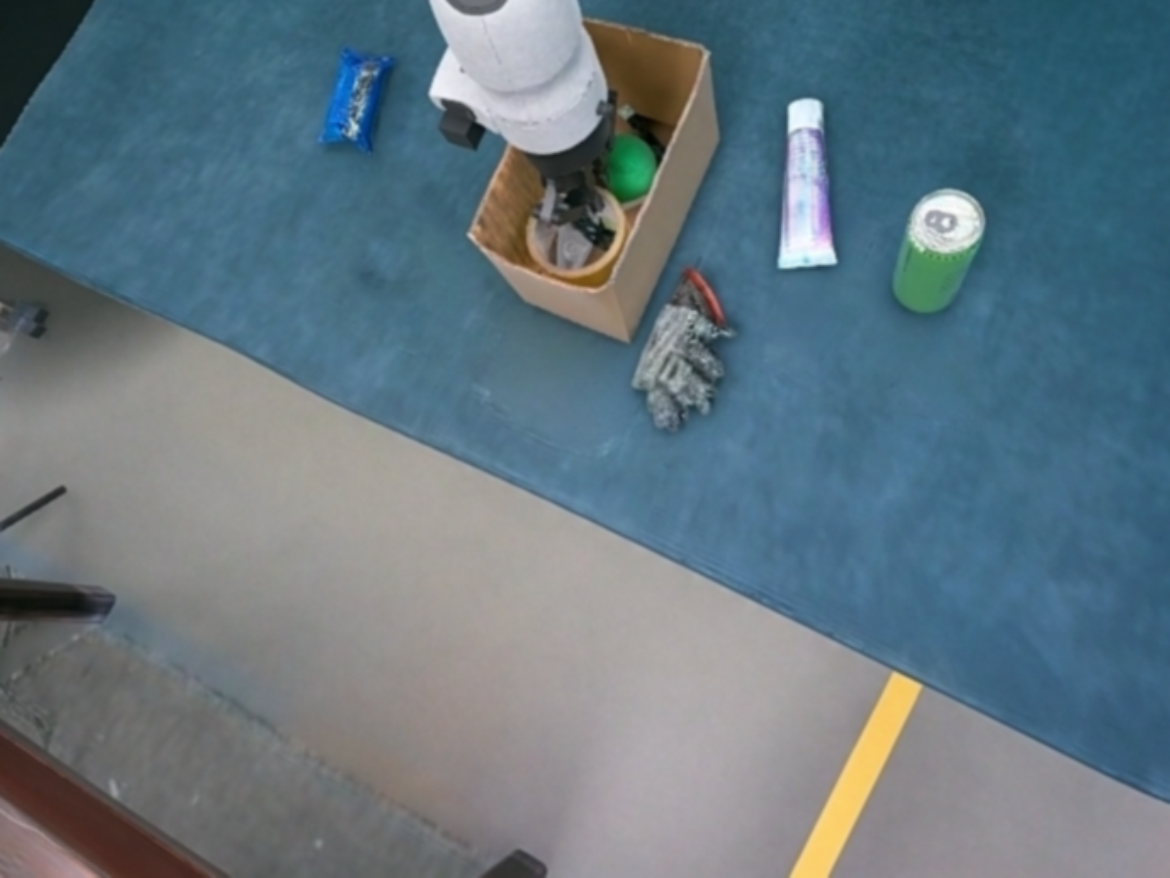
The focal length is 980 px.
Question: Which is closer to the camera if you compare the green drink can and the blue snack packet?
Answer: The green drink can.

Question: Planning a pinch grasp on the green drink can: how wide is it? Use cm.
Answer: 6.1 centimetres.

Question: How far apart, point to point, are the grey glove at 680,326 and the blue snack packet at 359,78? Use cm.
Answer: 45.0 centimetres.

